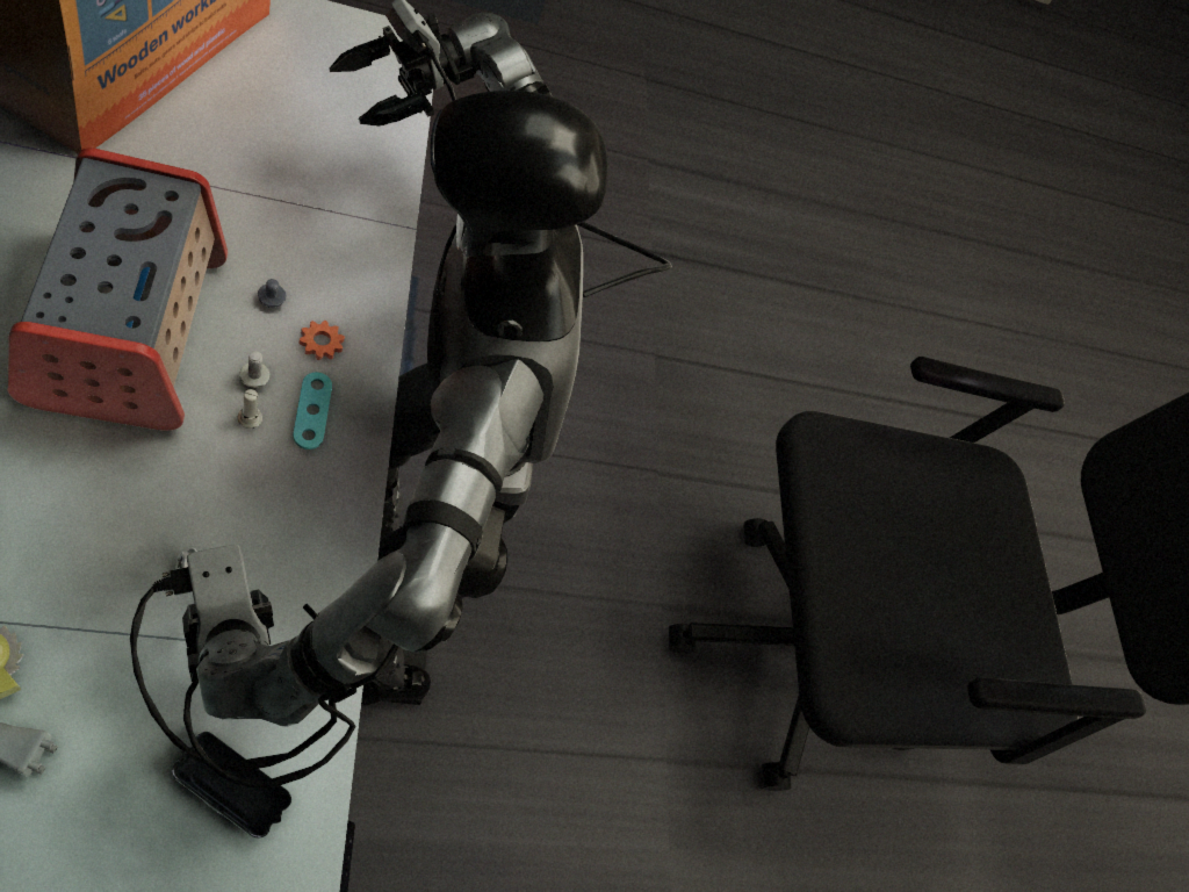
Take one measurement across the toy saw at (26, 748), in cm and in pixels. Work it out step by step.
Real span: about 4.1 cm
Edge pixels: (22, 774), (30, 728)
Span in pixels = sqrt((30 - 22)^2 + (774 - 728)^2) = 47 px
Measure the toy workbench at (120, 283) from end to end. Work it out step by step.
Real span: about 29.1 cm
Edge pixels: (85, 417), (153, 161)
Span in pixels = sqrt((153 - 85)^2 + (417 - 161)^2) = 265 px
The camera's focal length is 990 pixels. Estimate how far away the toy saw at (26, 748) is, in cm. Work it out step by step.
Depth = focal length * real span / span in pixels = 990 * 4.1 / 47 = 86.4 cm
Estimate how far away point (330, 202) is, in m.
1.347
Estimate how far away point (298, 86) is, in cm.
142.3
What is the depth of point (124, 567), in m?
1.047
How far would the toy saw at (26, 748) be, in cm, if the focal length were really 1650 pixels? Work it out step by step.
Depth = focal length * real span / span in pixels = 1650 * 4.1 / 47 = 143.9 cm
